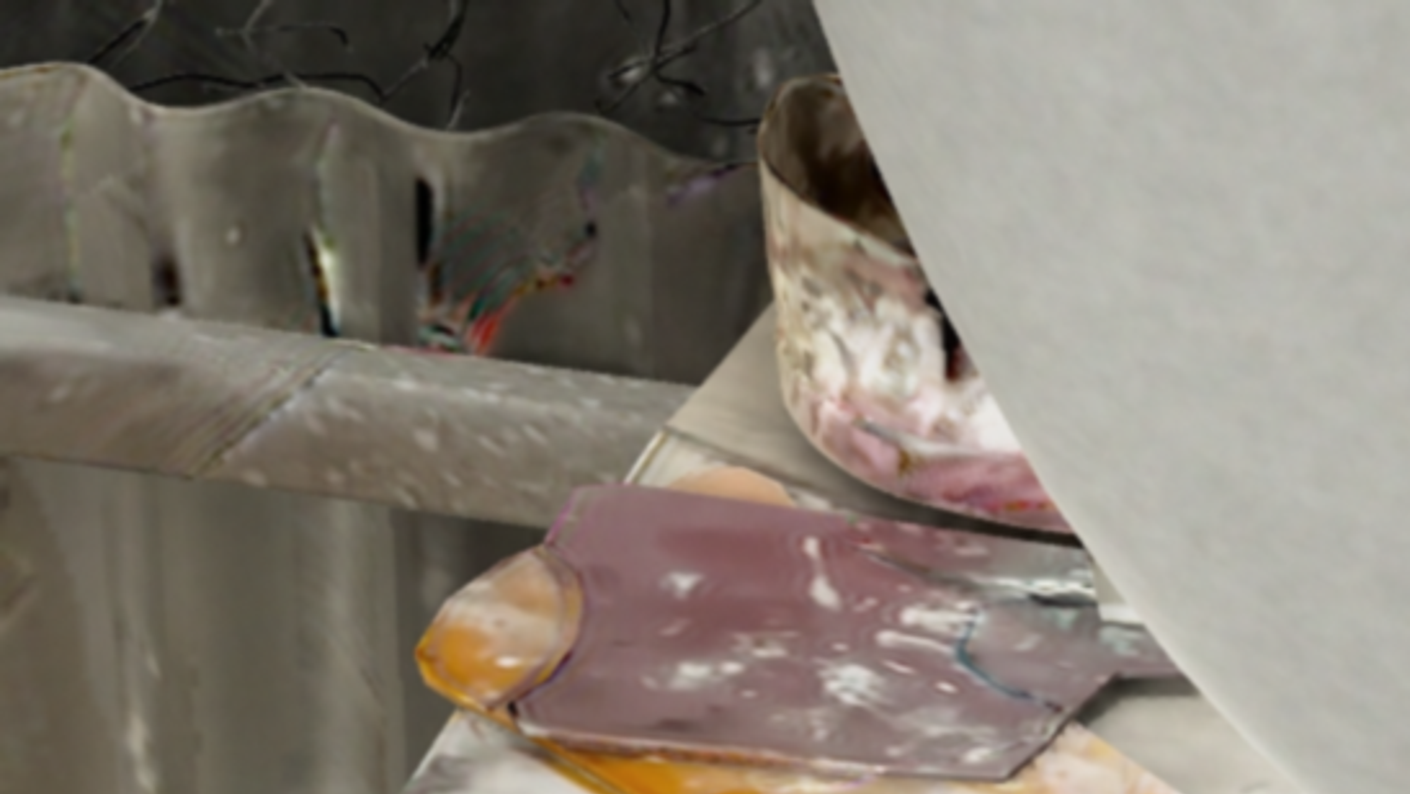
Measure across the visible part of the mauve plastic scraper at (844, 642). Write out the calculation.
Physical size ≈ 12.0 cm
Endpoints: (580, 609), (1124, 677)
Size in pixels = sqrt((1124 - 580)^2 + (677 - 609)^2) = 548 px
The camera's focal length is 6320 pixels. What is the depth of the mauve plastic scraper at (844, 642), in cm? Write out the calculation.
Depth = focal length * physical size / size in pixels = 6320 * 12.0 / 548 = 138.4 cm
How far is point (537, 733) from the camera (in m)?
1.330
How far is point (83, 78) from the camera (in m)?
1.660
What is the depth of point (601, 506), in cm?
141.5
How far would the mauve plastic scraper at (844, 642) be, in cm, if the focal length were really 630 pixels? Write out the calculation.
Depth = focal length * physical size / size in pixels = 630 * 12.0 / 548 = 13.8 cm
